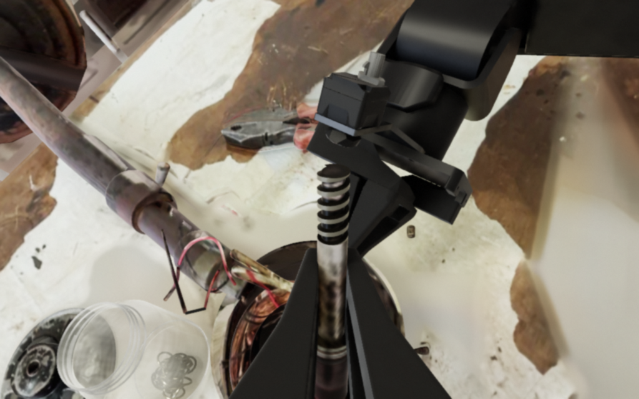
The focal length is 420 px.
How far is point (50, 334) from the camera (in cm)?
41.4
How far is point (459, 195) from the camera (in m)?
0.28
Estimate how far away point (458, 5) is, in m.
0.26
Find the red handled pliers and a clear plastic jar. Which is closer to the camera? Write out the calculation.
Red handled pliers: at (269, 130), depth ≈ 47.4 cm
Clear plastic jar: at (158, 361), depth ≈ 30.9 cm
Compare the depths: 30.9 < 47.4
Closer: clear plastic jar
